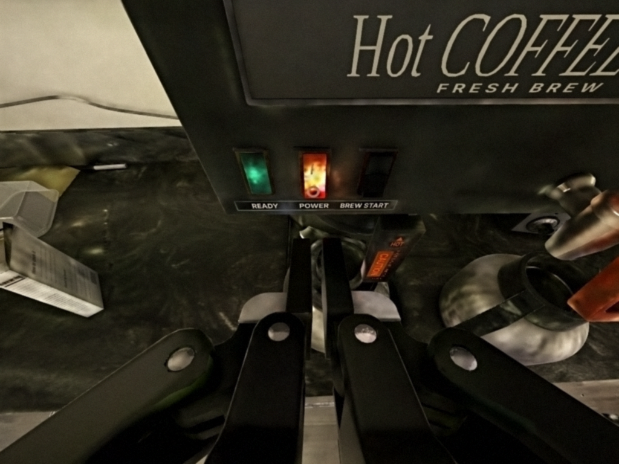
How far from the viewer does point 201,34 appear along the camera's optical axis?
2.65 inches

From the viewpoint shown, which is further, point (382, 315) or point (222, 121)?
point (222, 121)

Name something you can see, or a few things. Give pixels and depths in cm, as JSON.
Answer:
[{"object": "white cardboard box", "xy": [29, 261], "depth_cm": 33.6}]

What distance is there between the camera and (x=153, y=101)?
22.11 inches

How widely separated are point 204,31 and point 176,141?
0.69 metres

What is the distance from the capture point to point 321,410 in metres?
1.03

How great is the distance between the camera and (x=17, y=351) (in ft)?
1.29

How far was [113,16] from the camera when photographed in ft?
1.43

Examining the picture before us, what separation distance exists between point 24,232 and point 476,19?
574 mm

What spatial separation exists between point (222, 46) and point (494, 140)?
110 mm

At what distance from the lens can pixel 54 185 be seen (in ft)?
2.07

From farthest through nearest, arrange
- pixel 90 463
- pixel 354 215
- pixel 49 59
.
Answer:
pixel 49 59, pixel 354 215, pixel 90 463

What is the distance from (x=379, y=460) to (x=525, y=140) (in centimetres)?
12.7

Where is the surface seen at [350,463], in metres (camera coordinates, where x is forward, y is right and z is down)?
(0.041, 0.007, 0.042)

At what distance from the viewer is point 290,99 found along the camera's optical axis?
3.10 inches

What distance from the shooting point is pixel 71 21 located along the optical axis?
43.9cm

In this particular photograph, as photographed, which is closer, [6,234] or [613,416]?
[6,234]

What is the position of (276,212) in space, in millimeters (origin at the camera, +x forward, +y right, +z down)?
(135, -20, -12)
